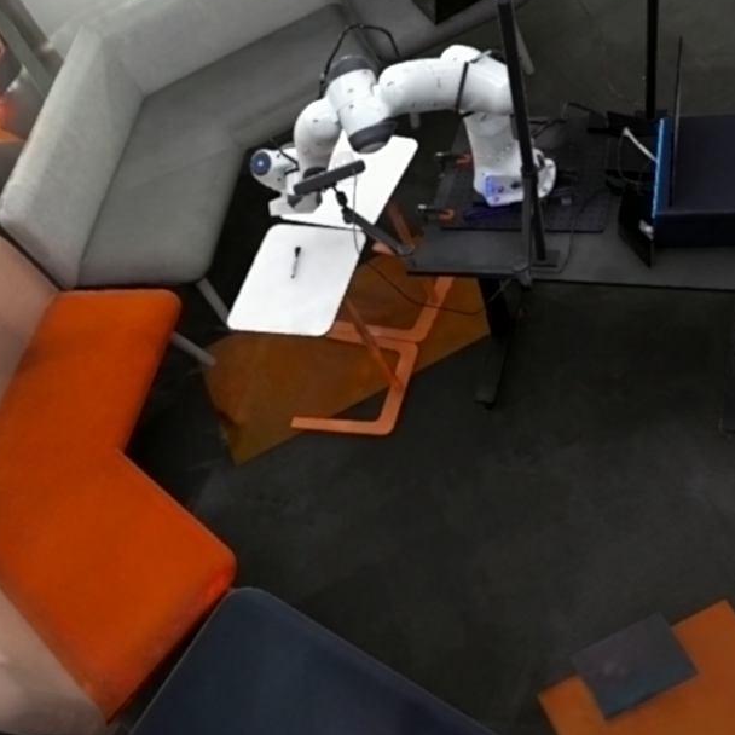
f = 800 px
### Compute the depth of pixel <724, 204> in camera coordinates.
(A) 3.5 metres (B) 1.9 metres
B

### Please compute the straight-line distance between the table near <304, 312> and pixel <724, 204>.
(A) 1.2 metres (B) 1.7 metres (C) 2.4 metres
A

### For this image, determine the depth of the table near <304, 312>.
(A) 1.2 metres (B) 2.5 metres
B

### Tell me how far into the scene pixel <25, 658> sits, measured from the camera.
(A) 3.6 metres (B) 1.2 metres (C) 2.1 metres
C

